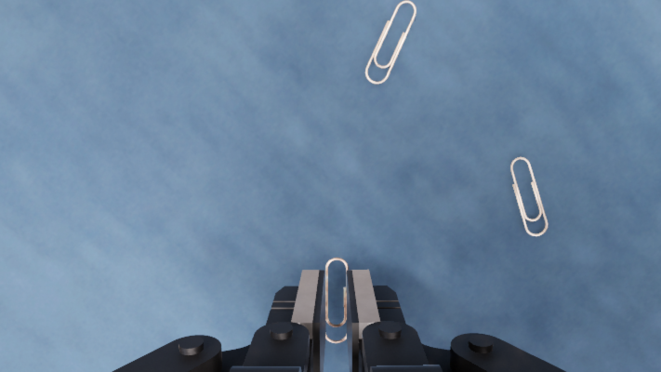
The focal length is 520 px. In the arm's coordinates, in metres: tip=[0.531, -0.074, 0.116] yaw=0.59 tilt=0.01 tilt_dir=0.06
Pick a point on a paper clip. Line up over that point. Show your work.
Paper clip: at (388, 22)
Where the gripper would land: (335, 274)
Offset right in the picture ≈ 0.017 m
Offset up in the picture ≈ 0.083 m
Picture right, in the arm's axes = (cos(yaw), sin(yaw)) = (cos(0.59), sin(0.59)) = (0.831, 0.556)
Picture up, in the arm's axes = (-sin(yaw), cos(yaw)) = (-0.556, 0.831)
Move = offset right × picture right + offset up × picture up = 0.017 × (0.831, 0.556) + 0.083 × (-0.556, 0.831) = (-0.032, 0.078) m
Goal = tip + move = (0.531, -0.074) + (-0.032, 0.078) = (0.499, 0.004) m
Distance to move = √((-0.032)² + 0.078²) = 0.084 m
Lined up already (within 0.02 m)? 0.084 ≥ 0.02, so no
